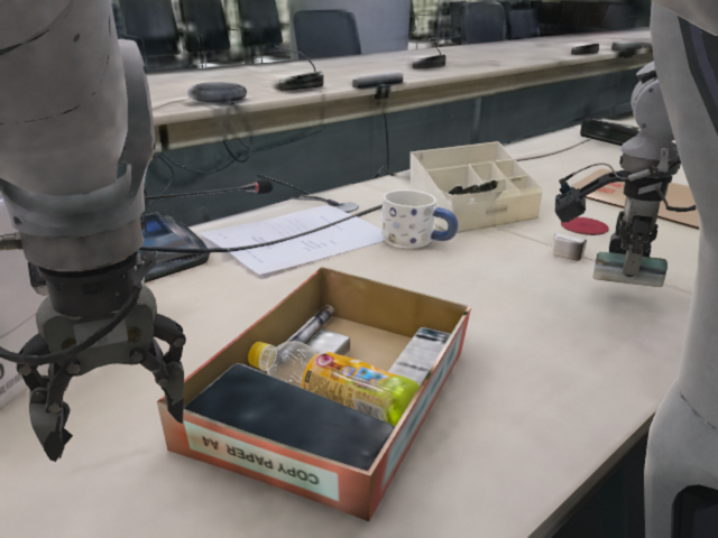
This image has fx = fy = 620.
- line length the eraser at (611, 271) to the white mug at (416, 211): 0.336 metres
- the white paper sheet at (349, 230) observed depth: 1.199 metres
- point (145, 131) depth from viewpoint: 0.373 metres
- the eraser at (611, 271) observed depth: 0.944 metres
- depth at the white mug at (416, 211): 1.092 metres
- deeper of point (231, 243) and the marker at (304, 332): point (231, 243)
- point (138, 218) z distance from camera: 0.415 metres
- nearest to cam (point (305, 379)|point (76, 268)): point (76, 268)
